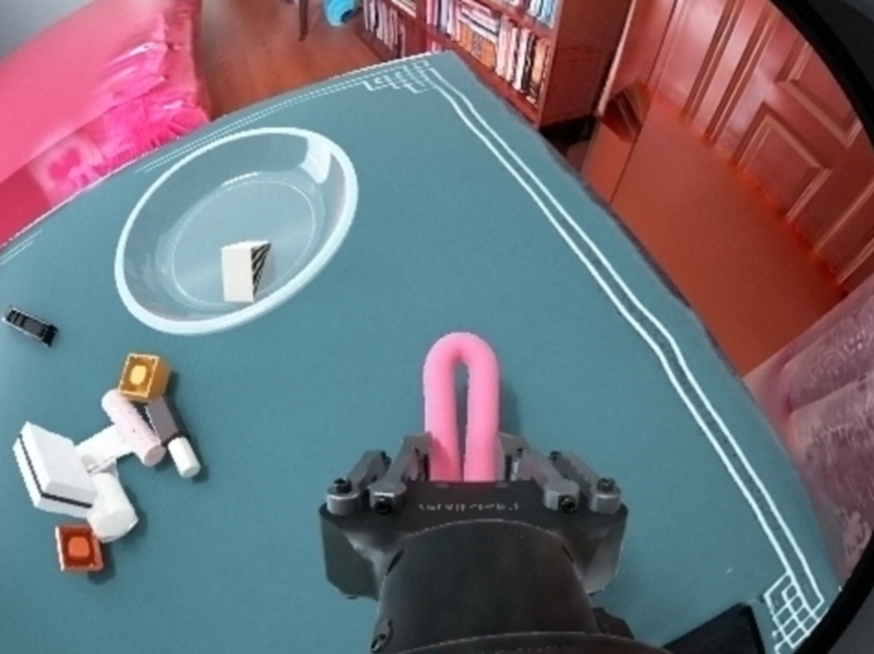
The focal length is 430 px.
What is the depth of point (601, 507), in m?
0.113
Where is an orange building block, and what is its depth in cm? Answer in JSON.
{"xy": [72, 553], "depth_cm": 19.4}
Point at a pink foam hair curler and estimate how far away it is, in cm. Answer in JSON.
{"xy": [437, 368], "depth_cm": 23.8}
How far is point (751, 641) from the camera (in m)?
0.191
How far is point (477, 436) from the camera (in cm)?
22.1
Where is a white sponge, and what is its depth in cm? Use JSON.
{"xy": [56, 464], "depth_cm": 19.0}
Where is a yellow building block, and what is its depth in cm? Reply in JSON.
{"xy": [146, 375], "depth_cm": 26.9}
